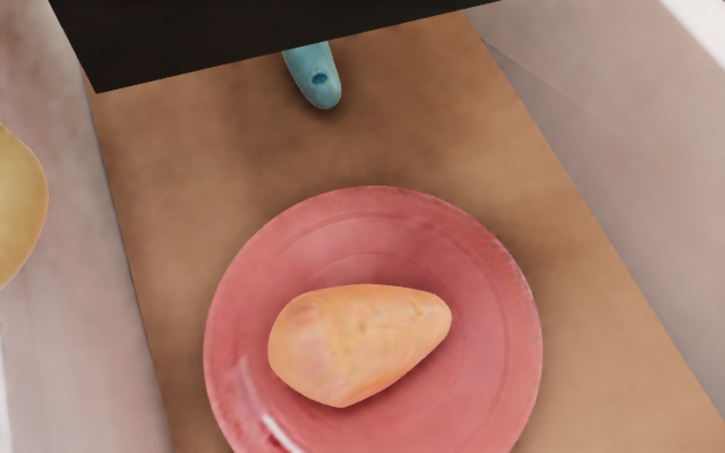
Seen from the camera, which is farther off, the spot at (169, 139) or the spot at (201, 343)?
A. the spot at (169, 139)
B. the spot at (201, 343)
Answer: A
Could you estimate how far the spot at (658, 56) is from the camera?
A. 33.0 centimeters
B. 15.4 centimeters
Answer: B
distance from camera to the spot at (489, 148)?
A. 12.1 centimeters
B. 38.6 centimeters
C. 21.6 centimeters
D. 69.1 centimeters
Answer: C
